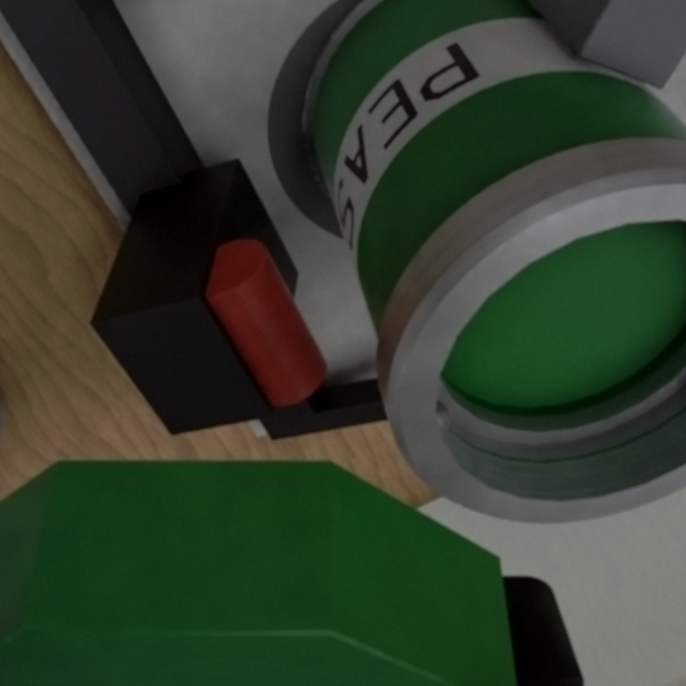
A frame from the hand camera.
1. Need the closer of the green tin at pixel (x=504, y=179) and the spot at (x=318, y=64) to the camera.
The green tin at pixel (x=504, y=179)
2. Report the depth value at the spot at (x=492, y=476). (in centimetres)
12.8 cm
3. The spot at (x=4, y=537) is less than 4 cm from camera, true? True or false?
False
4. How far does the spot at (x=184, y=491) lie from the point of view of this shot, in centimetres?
8.7 cm
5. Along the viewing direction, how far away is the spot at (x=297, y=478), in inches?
3.5 in
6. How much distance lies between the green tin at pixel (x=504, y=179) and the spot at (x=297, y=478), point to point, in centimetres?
4.1 cm
